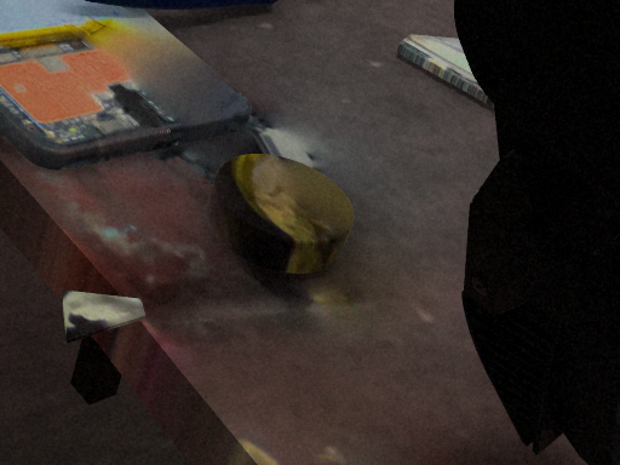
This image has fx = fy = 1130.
Question: Please report the distance between the lens and the surface at x=527, y=373. Use inches. Reply in plain English.
Answer: Roughly 8.8 inches.

Question: At what distance from the camera does the yellow tin near x=254, y=212 appear (inches)? Reply in plain English.
Answer: The yellow tin near x=254, y=212 sits about 11.0 inches away.

Question: I need to know: is the surface at x=569, y=53 over 10 inches from the camera? Answer yes or no.
Answer: no

